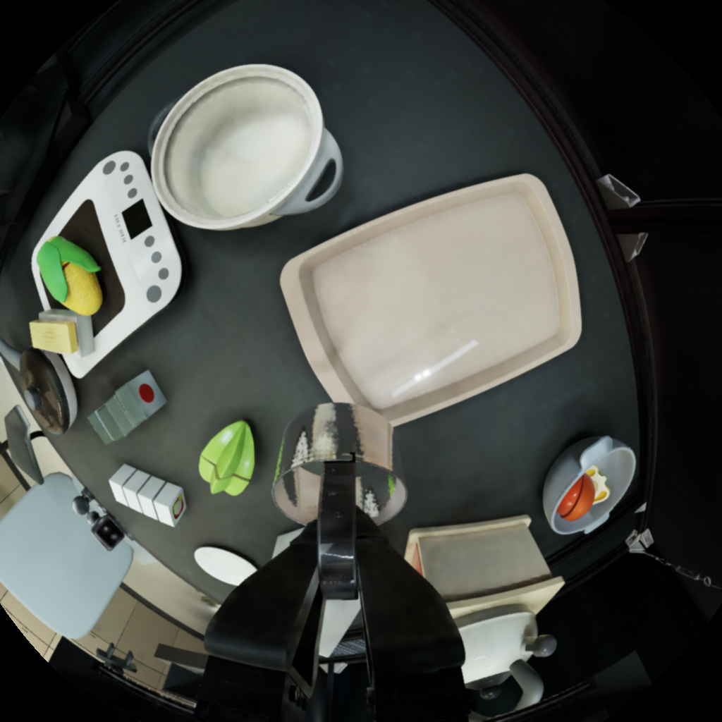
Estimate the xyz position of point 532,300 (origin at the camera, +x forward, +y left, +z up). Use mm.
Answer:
(211, -138, 49)

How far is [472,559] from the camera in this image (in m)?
0.247

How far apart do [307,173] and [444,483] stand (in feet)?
0.927

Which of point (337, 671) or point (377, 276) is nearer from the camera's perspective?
point (377, 276)

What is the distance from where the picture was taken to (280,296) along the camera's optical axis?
0.705ft

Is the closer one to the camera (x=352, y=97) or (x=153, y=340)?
(x=352, y=97)

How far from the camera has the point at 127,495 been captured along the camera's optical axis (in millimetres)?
245

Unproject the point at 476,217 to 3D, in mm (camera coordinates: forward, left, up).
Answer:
(192, -85, 106)

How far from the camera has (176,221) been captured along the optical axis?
0.193 m

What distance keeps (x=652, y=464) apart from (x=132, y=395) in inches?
24.40

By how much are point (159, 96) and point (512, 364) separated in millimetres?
398

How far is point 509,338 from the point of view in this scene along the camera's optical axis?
22.2cm

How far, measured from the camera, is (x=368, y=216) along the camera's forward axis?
0.196 meters

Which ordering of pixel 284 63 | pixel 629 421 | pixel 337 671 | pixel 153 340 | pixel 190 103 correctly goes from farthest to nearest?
pixel 337 671, pixel 629 421, pixel 153 340, pixel 284 63, pixel 190 103

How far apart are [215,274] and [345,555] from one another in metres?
0.212

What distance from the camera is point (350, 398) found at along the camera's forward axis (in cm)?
22.7

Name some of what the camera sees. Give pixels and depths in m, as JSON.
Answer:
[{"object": "blue-grey pot", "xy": [620, 460], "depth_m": 0.237}, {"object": "silver biscuit cutter", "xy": [333, 498], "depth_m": 0.088}, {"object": "pink tray", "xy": [508, 300], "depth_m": 0.212}, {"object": "white round pot", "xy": [255, 140], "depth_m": 0.173}, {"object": "white sushi slice", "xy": [152, 490], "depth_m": 0.257}]

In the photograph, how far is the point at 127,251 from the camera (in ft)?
0.551
